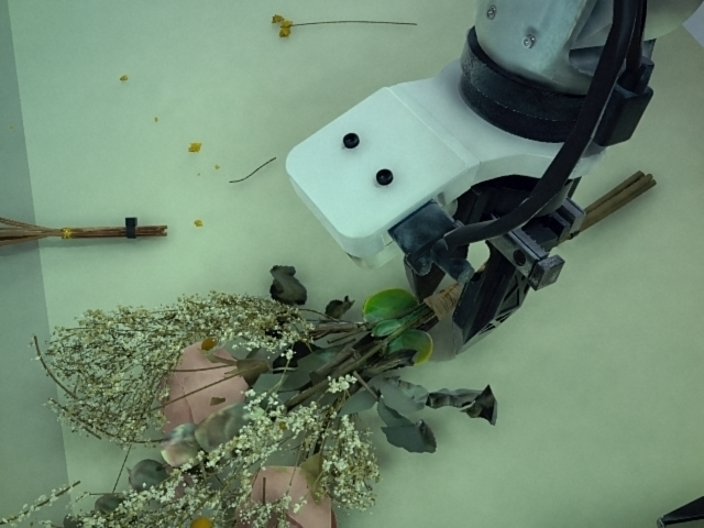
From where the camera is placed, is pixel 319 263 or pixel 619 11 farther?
pixel 319 263

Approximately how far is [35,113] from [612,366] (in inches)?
14.80

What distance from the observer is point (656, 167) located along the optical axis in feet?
1.31

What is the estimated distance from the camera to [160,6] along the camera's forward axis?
53.3cm

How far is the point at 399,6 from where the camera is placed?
497 millimetres

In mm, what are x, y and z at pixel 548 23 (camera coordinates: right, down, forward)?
(59, -72, 234)

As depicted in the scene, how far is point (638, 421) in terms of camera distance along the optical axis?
1.084 feet

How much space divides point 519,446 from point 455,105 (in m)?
0.15

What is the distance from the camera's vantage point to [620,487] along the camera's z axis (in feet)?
1.04

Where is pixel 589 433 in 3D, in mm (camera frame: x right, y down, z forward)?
(101, 72, 331)

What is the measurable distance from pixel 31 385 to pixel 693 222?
335 millimetres

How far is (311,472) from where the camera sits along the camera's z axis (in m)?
0.31

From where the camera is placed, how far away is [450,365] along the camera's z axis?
0.36 metres

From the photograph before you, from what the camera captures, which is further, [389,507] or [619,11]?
[389,507]

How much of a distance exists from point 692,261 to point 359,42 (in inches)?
9.37

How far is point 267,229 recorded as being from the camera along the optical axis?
0.41m

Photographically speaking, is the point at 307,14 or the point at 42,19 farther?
the point at 42,19
